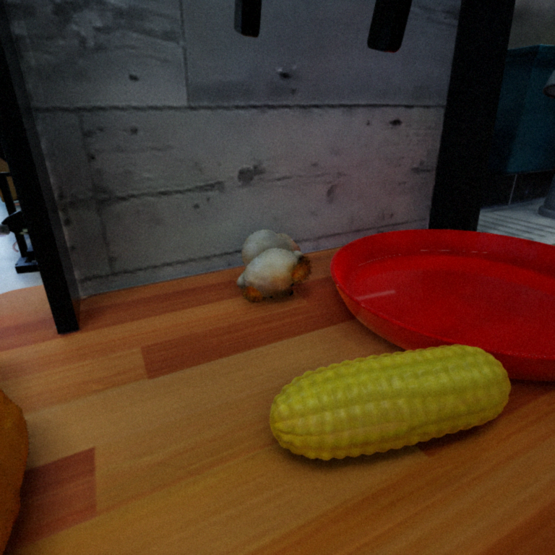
The distance between the lens and point (257,358) is 0.19 metres.
distance from the white plush animal at (274,268) to the yellow corn at (333,415) is roughly 0.12 metres
From where the picture was taken, point (485,84) is about 0.30 metres away.
distance from point (42,422) to point (485,84) is roughly 0.37 metres
A straight line from point (367,343) to point (257,358) would be 0.06 metres long.
Checking the yellow corn at (333,415) against point (87,410), the farther from the camera turns out to be point (87,410).
